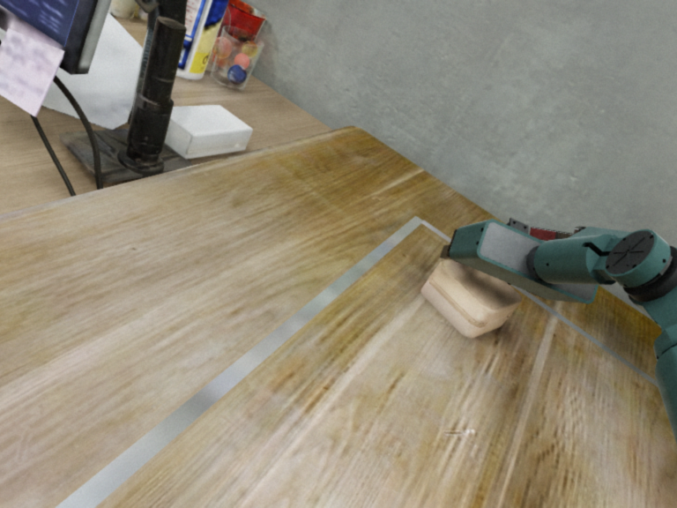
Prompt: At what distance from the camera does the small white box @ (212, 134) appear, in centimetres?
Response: 81.2

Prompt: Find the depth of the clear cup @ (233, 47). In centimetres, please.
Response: 105.9

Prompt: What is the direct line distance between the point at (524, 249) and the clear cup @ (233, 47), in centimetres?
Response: 73.7

